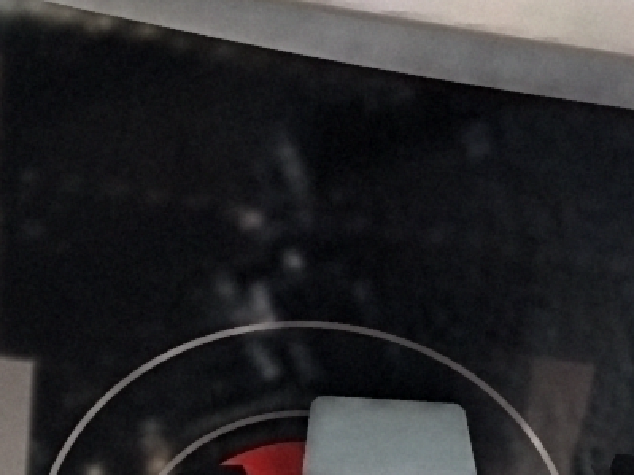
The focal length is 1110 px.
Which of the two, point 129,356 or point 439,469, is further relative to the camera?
point 129,356

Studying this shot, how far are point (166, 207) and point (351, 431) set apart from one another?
0.142 ft

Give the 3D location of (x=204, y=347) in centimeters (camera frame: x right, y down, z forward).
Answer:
(-1.8, 1.7, 17.4)

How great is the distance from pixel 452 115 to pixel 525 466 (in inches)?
2.31

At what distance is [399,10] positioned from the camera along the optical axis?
0.531 feet

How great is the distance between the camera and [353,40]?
0.159 meters

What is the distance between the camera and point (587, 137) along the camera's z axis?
162 millimetres

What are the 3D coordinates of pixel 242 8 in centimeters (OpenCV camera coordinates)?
(-1.0, -3.2, 15.9)

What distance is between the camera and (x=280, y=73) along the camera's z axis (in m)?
0.161

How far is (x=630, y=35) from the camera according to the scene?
0.529ft

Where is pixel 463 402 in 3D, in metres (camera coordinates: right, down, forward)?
(0.023, 0.026, 0.174)

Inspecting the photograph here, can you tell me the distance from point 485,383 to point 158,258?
0.178 ft

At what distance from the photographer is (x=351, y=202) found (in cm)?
16.6

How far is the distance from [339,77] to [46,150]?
44mm

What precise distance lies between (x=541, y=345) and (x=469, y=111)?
0.038m

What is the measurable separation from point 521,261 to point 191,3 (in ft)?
0.201

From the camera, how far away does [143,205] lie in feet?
0.550

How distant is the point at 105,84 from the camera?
0.163 meters

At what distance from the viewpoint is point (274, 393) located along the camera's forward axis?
17.5 cm
